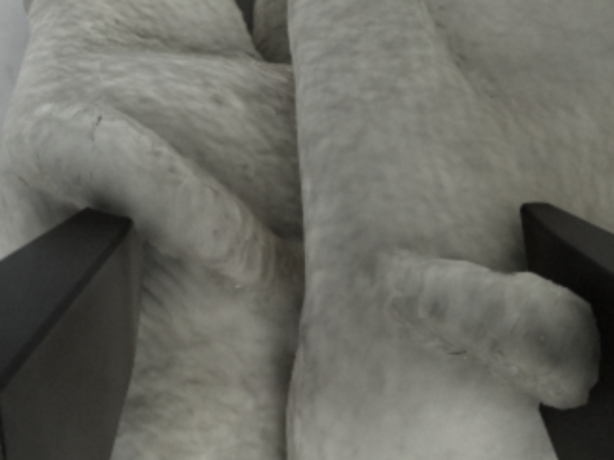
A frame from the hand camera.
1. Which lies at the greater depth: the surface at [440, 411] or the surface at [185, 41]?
surface at [185, 41]
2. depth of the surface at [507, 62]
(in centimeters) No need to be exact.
12
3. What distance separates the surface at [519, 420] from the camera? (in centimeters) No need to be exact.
10
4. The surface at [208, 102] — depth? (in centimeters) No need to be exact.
12
